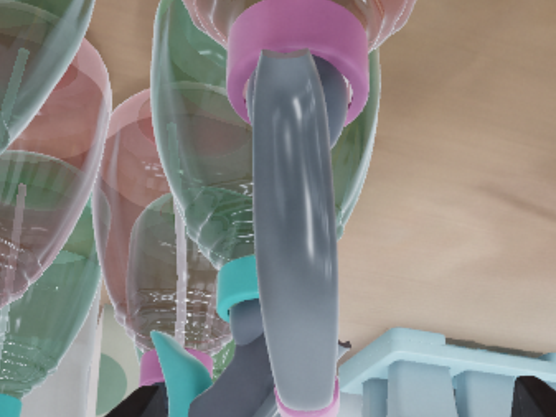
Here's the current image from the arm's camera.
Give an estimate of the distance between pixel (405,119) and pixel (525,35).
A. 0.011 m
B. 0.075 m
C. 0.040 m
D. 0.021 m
B. 0.075 m
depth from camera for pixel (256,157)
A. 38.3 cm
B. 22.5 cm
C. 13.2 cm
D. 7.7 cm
C. 13.2 cm
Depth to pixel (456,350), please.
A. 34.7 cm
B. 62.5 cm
B. 62.5 cm
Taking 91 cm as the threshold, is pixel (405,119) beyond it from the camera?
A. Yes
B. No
B. No
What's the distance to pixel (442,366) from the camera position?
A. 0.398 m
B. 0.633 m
B. 0.633 m
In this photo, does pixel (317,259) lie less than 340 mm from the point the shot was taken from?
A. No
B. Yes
B. Yes
